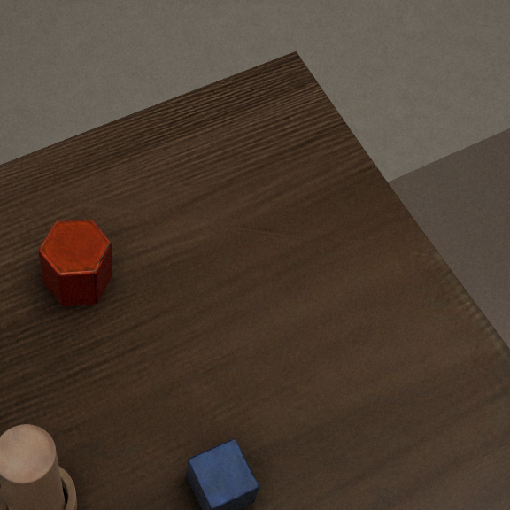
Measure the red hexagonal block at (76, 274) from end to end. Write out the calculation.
Real span ≈ 5.2 cm
Opposite edges: (73, 220), (78, 305)
Apparent span = √((78 − 73)² + (305 − 220)²) = 85 px
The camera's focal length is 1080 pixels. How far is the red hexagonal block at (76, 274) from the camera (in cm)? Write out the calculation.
Distance from the camera = focal length × real span / apparent span = 1080 × 5.2 / 85 = 66.1 cm
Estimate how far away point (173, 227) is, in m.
0.69
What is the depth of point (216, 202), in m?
0.70
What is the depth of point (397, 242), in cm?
69.7
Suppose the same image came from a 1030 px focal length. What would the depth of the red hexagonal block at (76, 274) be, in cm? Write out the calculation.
Distance from the camera = focal length × real span / apparent span = 1030 × 5.2 / 85 = 63.0 cm
